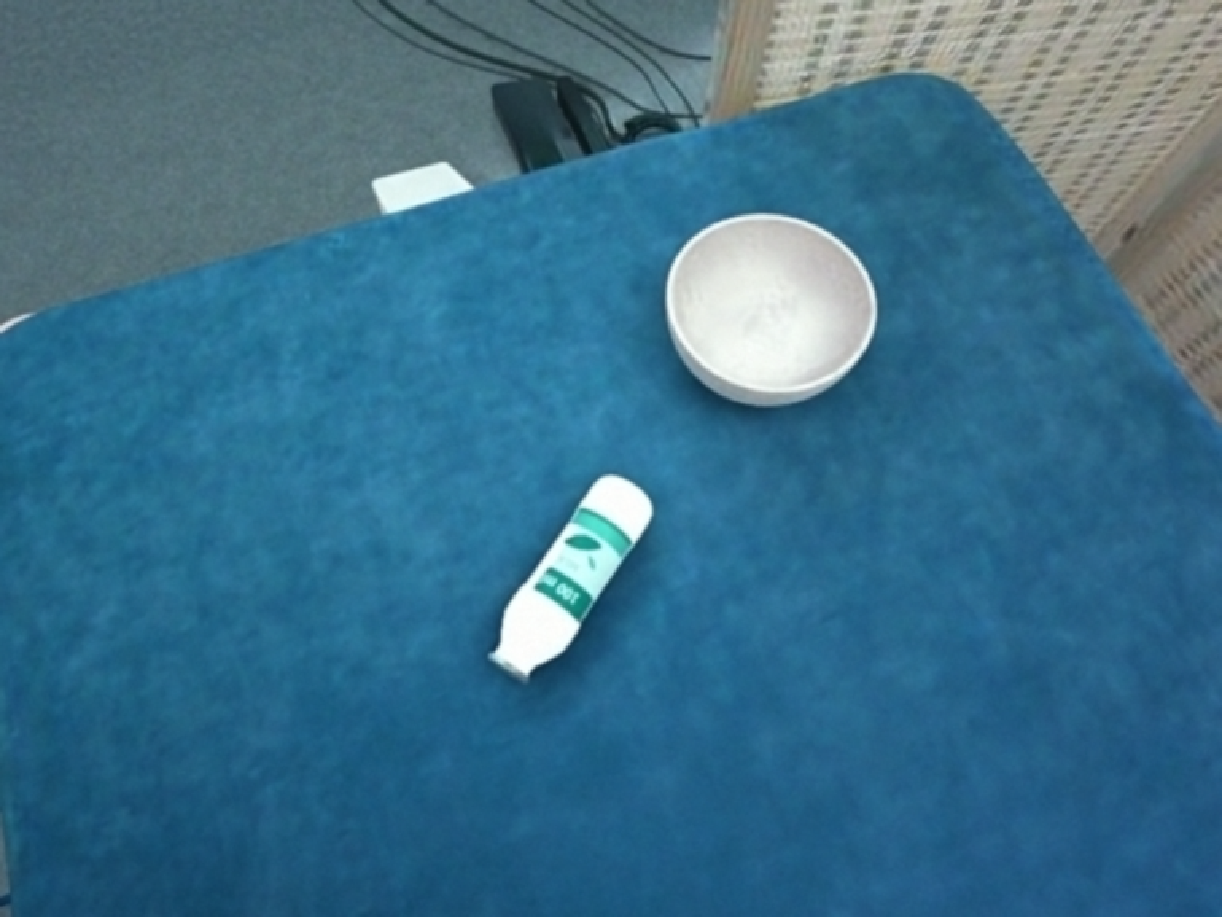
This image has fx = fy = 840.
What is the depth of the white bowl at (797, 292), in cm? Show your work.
Physical span ≈ 11.8 cm
Edge pixels: (667, 310), (876, 310)
Span in pixels = 876 - 667 = 209 px
Depth = focal length · physical span / span in pixels = 840 · 11.8 / 209 = 47.4 cm
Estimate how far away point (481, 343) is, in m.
0.527
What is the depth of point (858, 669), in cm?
45.1
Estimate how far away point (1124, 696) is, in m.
0.448
